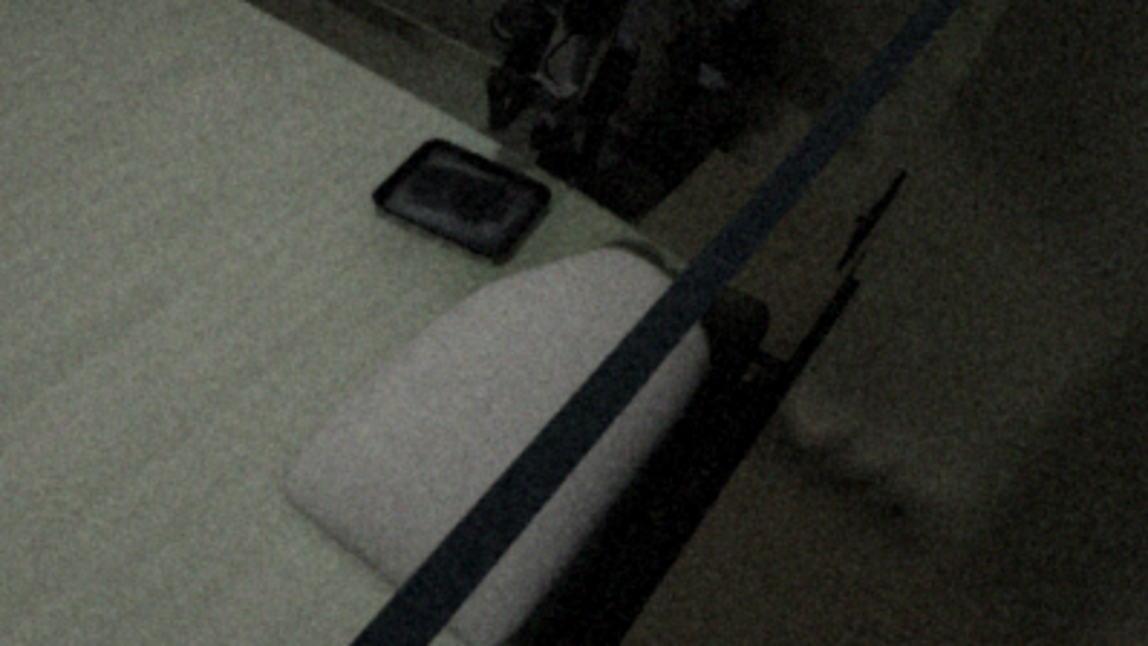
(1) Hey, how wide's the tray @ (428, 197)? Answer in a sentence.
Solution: Edge to edge, the tray @ (428, 197) spans about 0.25 m.
